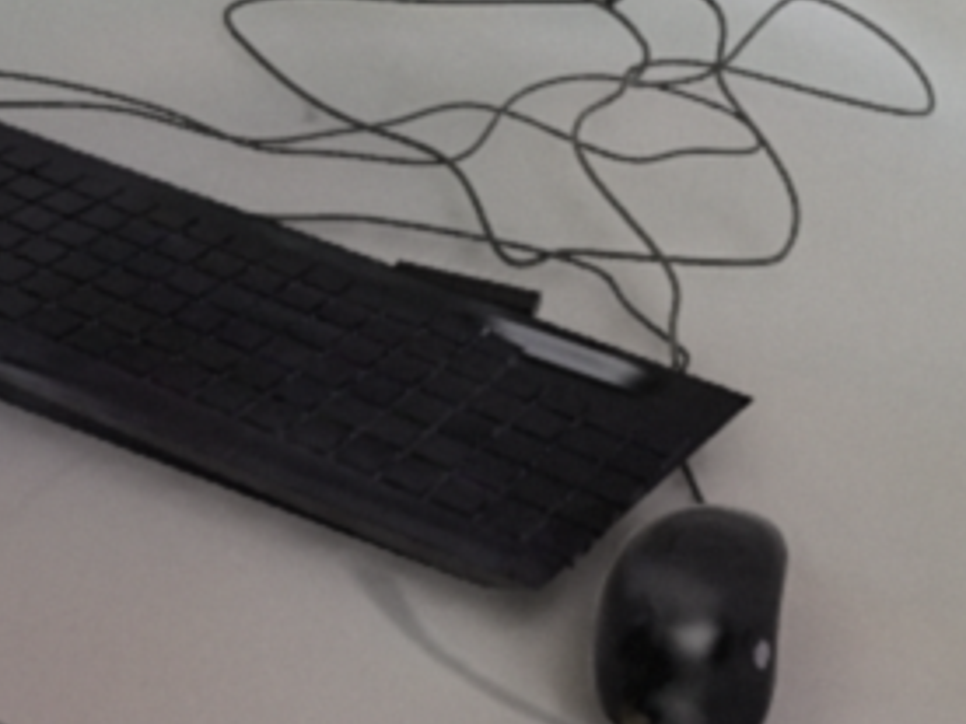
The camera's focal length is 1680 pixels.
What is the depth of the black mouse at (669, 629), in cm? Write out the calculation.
Actual size ≈ 5.6 cm
Edge pixels: (591, 622), (776, 640)
Size in the image = √((776 - 591)² + (640 - 622)²) = 186 px
Depth = focal length × actual size / size in the image = 1680 × 5.6 / 186 = 50.6 cm
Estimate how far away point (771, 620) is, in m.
0.51
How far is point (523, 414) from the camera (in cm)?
59.2
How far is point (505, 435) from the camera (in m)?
0.58
